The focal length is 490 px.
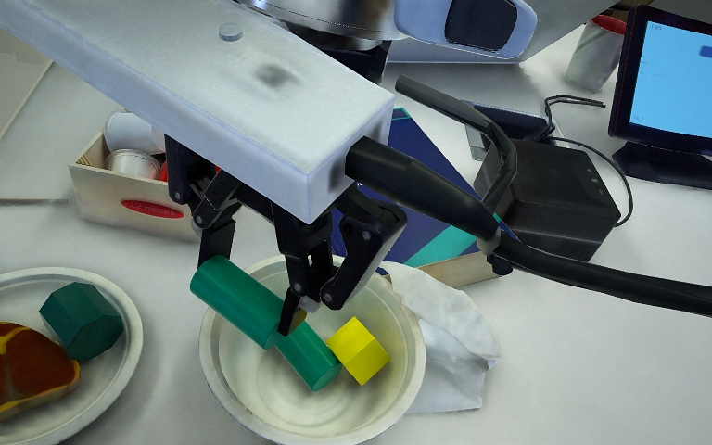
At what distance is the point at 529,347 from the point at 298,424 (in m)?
0.221

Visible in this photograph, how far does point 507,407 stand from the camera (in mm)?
397

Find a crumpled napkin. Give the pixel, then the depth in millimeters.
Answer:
(456, 342), 429 millimeters

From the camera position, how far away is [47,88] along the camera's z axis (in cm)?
58.0

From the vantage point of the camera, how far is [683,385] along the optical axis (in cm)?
45.0

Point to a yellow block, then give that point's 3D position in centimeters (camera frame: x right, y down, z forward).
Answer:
(354,341), at (-0.1, 8.6, 35.9)

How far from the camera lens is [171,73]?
0.410ft

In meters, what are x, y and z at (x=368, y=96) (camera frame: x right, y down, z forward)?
(0.003, -0.032, 0.125)

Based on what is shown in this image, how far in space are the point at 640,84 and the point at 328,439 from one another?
0.632m

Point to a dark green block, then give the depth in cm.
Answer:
[86, 310], 33.8 cm

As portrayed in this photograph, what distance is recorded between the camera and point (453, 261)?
448 mm

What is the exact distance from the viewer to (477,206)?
4.35 inches

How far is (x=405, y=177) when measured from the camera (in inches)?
4.45

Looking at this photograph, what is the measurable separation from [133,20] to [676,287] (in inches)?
5.80

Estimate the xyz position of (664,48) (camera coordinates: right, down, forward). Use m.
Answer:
(0.416, -0.235, 0.667)

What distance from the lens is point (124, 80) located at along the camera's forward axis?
0.131 m

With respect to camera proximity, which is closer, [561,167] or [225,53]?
[225,53]

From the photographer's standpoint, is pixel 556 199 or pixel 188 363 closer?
pixel 188 363

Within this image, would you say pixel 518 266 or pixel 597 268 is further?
pixel 518 266

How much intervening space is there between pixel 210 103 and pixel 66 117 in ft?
1.717
